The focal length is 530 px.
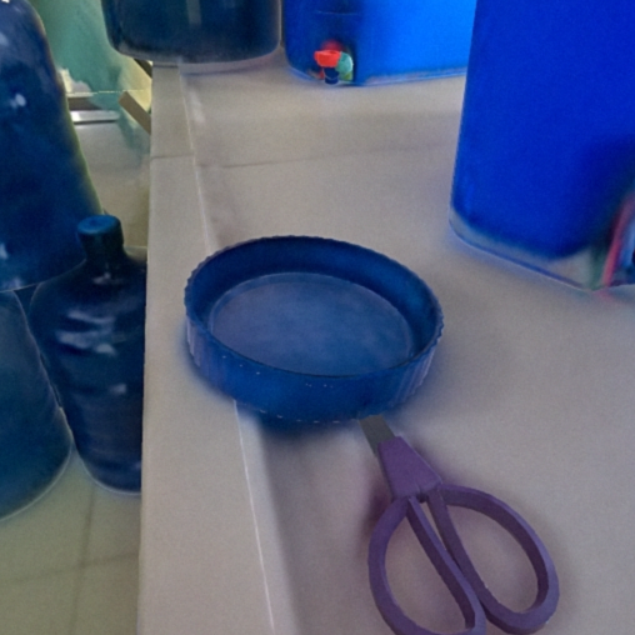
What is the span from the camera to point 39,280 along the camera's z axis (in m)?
0.764

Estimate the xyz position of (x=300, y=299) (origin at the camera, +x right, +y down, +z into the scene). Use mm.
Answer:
(-9, -10, 283)

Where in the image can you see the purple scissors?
(406, 500)

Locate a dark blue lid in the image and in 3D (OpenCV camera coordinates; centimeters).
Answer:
[350, 363], at (1.5, 2.1, 24.4)

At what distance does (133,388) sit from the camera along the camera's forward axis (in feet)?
2.659

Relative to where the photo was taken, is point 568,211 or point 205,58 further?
point 205,58

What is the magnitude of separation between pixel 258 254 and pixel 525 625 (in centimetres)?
20.1

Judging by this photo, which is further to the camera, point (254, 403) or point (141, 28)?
point (141, 28)

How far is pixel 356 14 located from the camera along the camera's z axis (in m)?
0.634

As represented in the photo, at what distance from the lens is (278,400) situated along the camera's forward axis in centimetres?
20.9

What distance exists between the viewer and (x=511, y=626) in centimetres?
15.8

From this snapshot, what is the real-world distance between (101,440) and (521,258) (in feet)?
2.525

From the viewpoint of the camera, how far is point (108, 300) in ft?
2.512

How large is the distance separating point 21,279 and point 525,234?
2.284ft

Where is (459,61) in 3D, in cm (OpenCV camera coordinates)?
(19.6, -35.4, 71.6)

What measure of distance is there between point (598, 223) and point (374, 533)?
0.632 feet

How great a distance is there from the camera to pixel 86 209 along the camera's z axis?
792 millimetres

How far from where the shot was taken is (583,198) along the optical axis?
267mm

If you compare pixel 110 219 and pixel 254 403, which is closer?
pixel 254 403
